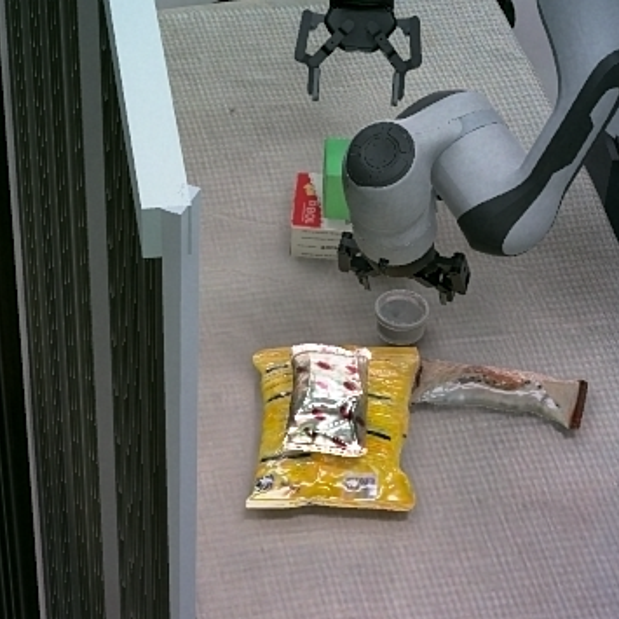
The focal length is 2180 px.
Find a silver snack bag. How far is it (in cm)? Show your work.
Pixel: (340, 429)
Edges: (291, 397), (367, 402)
Size in pixels = √((367 − 291)² + (402 − 397)²) = 76 px
True size ≈ 8.2 cm
Distance = focal length × true size / size in pixels = 2180 × 8.2 / 76 = 235.2 cm
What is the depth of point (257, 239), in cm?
263.0
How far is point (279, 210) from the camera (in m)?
2.67
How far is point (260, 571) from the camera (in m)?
2.26
